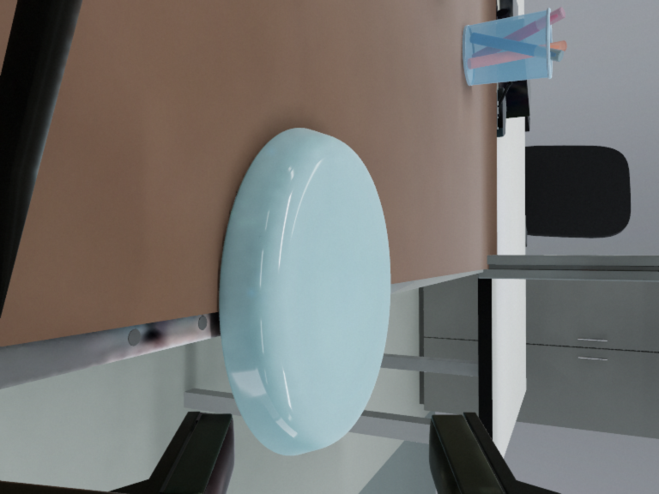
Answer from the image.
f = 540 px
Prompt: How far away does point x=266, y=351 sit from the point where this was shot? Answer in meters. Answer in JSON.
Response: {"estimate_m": 0.233}

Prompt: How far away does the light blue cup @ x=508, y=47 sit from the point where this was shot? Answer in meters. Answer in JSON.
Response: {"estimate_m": 0.716}

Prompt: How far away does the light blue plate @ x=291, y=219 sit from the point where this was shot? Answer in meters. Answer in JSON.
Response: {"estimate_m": 0.245}

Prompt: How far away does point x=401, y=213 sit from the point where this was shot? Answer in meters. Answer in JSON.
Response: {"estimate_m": 0.478}

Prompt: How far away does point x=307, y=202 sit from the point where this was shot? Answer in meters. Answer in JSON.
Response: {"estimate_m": 0.259}

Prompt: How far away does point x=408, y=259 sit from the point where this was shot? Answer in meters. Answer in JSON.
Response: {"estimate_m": 0.497}

